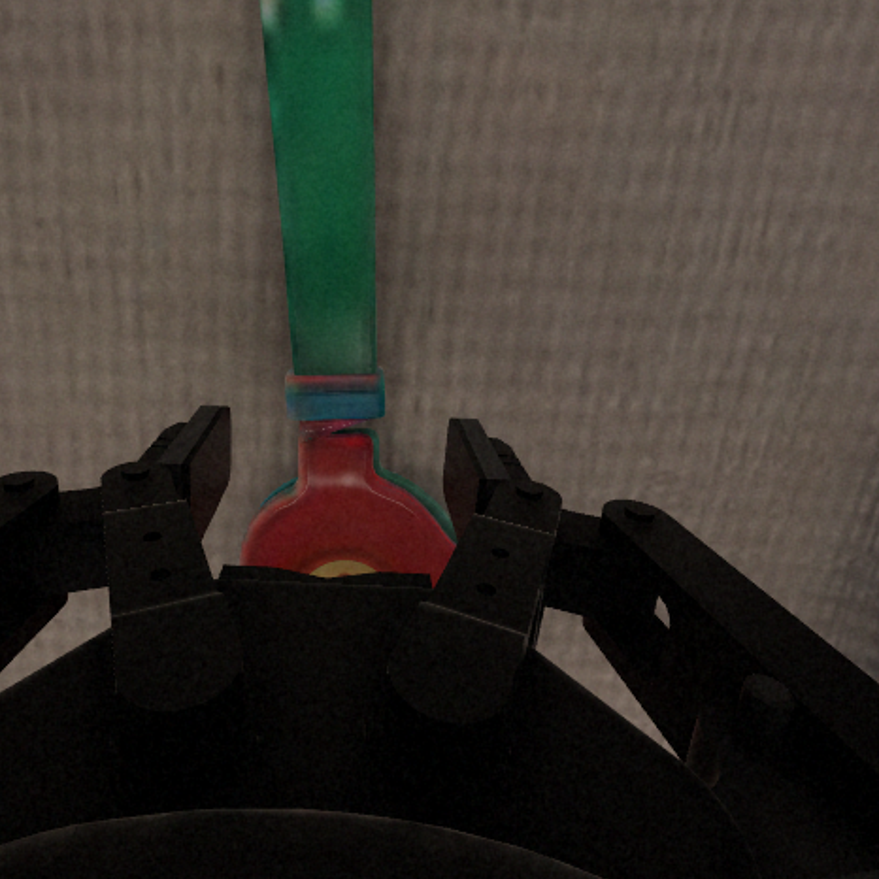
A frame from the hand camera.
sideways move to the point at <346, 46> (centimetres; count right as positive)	0.2
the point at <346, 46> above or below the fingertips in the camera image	above
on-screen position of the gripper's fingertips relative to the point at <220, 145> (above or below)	below
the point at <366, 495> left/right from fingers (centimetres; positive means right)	0.8
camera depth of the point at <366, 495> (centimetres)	19.3
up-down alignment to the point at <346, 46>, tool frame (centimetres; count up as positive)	10.2
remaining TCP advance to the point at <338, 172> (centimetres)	3.6
